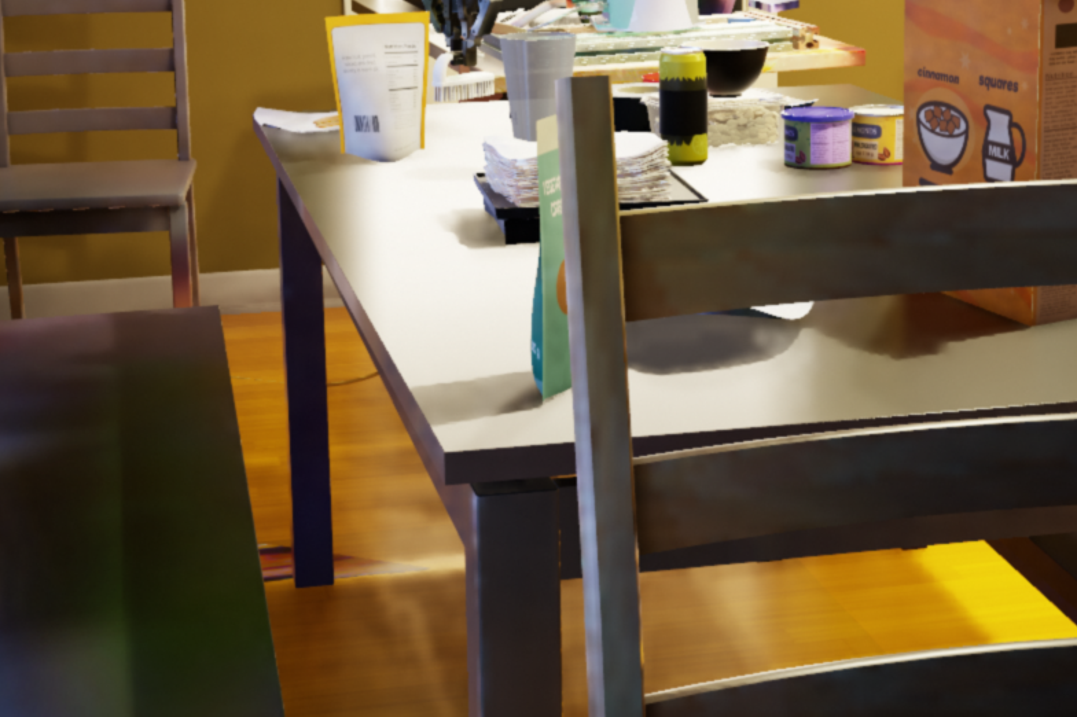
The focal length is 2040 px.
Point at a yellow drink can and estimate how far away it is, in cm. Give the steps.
Position in the image: (675, 80)
Endpoints: (684, 47), (684, 166)
Apparent span = 166 - 47 = 119 px
Physical span ≈ 14.9 cm
Depth = focal length · physical span / apparent span = 2040 · 14.9 / 119 = 255.4 cm
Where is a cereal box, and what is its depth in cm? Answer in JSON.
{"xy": [962, 54], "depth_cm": 178.6}
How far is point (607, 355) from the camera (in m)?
1.080
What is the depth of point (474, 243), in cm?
211.3
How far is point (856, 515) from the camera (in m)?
1.145
